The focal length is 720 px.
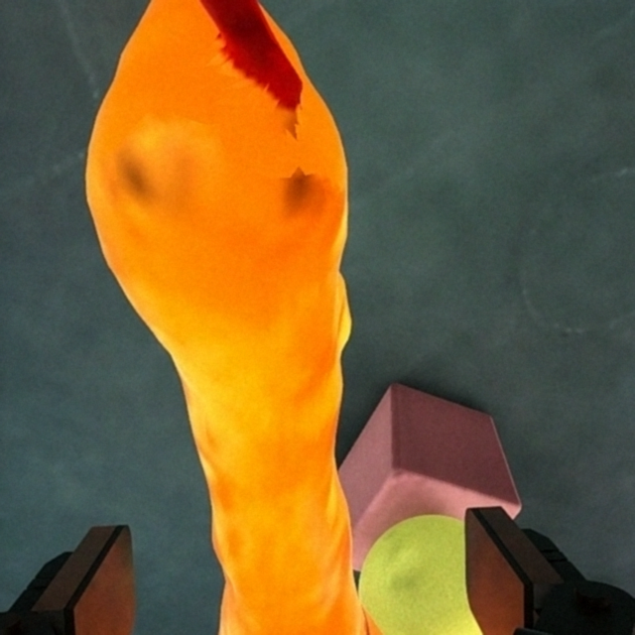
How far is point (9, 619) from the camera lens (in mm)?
102

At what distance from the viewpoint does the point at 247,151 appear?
8.2 cm

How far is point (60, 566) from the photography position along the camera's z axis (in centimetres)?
13.4

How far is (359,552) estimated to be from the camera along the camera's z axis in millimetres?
346

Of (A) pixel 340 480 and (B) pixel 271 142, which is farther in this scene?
(A) pixel 340 480

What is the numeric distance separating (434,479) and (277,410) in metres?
0.23

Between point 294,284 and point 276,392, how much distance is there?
0.065 ft

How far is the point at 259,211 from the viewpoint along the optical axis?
0.271ft

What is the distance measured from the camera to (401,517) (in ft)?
1.10

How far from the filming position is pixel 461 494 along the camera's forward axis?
0.33 meters

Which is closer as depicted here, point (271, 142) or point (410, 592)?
point (271, 142)

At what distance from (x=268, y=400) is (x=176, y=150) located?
0.133 ft

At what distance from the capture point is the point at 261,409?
0.11 m

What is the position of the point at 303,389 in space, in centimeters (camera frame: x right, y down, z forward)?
(-0.2, 1.1, 10.6)

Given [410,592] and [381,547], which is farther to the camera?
[381,547]

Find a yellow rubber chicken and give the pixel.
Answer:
(231, 171)

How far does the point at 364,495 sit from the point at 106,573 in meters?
0.23

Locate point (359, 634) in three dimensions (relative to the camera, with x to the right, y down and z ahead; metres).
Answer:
(0.009, 0.067, 0.151)
